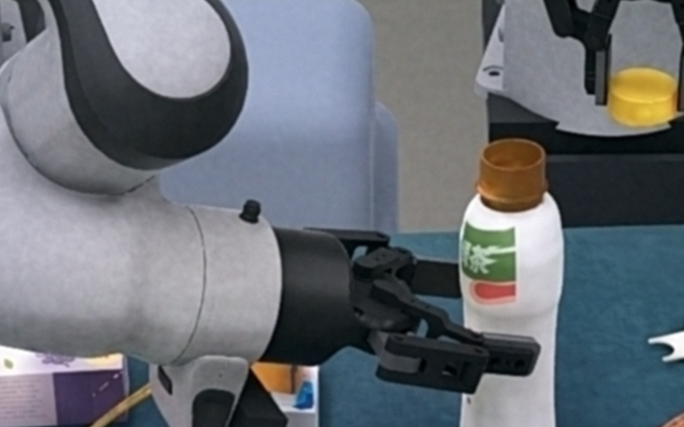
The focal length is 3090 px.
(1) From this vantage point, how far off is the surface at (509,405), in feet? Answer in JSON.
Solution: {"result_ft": 5.8}
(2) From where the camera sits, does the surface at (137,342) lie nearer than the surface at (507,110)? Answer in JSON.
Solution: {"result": true}
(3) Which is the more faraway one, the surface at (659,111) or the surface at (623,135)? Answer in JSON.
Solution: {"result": "surface at (623,135)"}
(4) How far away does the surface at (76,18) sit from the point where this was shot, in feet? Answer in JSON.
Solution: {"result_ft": 5.1}
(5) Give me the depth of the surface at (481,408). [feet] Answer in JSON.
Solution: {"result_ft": 5.8}
